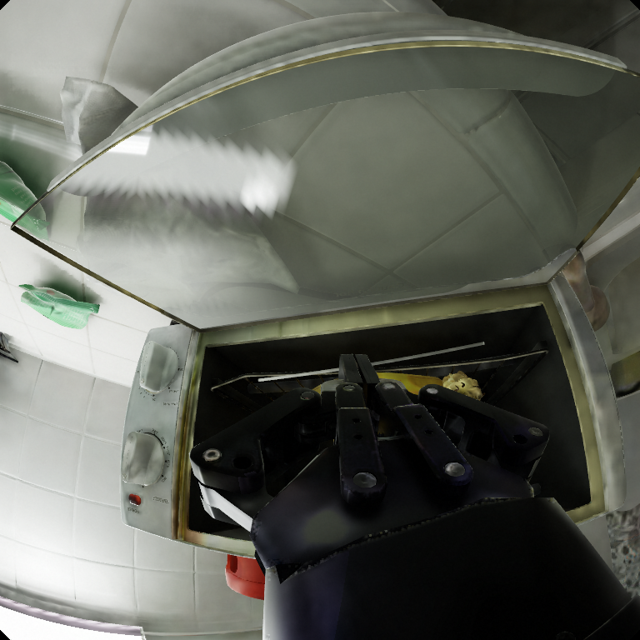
<question>Depth of the green wrapper located at column 56, row 303 from the viewer?
A: 47 centimeters B: 32 centimeters C: 22 centimeters D: 15 centimeters</question>
<answer>C: 22 centimeters</answer>
<question>The spot at column 410, row 599 and the spot at column 172, row 323: which one is nearer to the camera?
A: the spot at column 410, row 599 B: the spot at column 172, row 323</question>
<answer>A: the spot at column 410, row 599</answer>
<question>I'd like the distance from the camera to the spot at column 562, row 362.
A: 2 centimeters B: 4 centimeters C: 16 centimeters D: 8 centimeters</question>
<answer>C: 16 centimeters</answer>
<question>Does the spot at column 117, row 377 appear closer to the camera than the spot at column 255, row 455 in this picture?
A: No B: Yes</question>
<answer>A: No</answer>
<question>The spot at column 130, row 112 or the spot at column 150, row 515, farther from camera?
A: the spot at column 150, row 515 B: the spot at column 130, row 112</question>
<answer>A: the spot at column 150, row 515</answer>
<question>need distance the spot at column 150, row 515 to the green wrapper located at column 56, row 303
A: 8 centimeters B: 21 centimeters C: 13 centimeters D: 34 centimeters</question>
<answer>B: 21 centimeters</answer>
